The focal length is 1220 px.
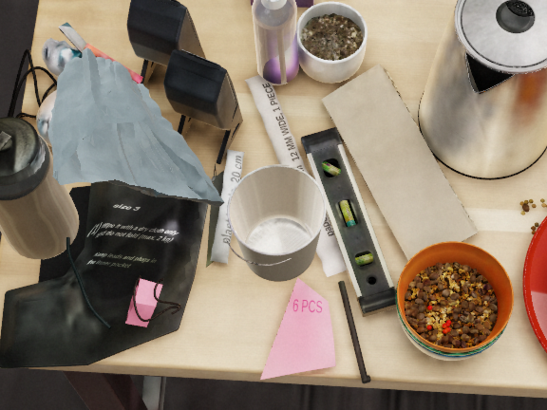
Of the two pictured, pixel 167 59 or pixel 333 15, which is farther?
pixel 333 15

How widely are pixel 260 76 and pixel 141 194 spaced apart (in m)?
0.204

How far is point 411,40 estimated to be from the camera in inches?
56.80

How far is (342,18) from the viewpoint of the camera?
1.416 metres

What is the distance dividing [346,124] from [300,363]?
28.2cm

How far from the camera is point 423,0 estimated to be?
4.801ft

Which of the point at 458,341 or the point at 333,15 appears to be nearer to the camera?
the point at 458,341

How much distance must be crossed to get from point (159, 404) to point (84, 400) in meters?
0.433

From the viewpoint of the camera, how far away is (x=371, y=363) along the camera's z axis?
1294mm

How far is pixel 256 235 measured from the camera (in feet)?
4.432

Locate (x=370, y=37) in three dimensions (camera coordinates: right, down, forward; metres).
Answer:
(0.115, -0.198, 1.446)

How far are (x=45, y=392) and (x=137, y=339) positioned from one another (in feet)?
3.488

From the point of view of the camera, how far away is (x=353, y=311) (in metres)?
1.316

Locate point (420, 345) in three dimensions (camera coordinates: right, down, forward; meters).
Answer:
(0.150, 0.144, 1.246)

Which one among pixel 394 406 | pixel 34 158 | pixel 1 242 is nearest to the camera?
pixel 34 158

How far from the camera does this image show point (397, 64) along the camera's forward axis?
56.34 inches

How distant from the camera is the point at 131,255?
1.315 metres
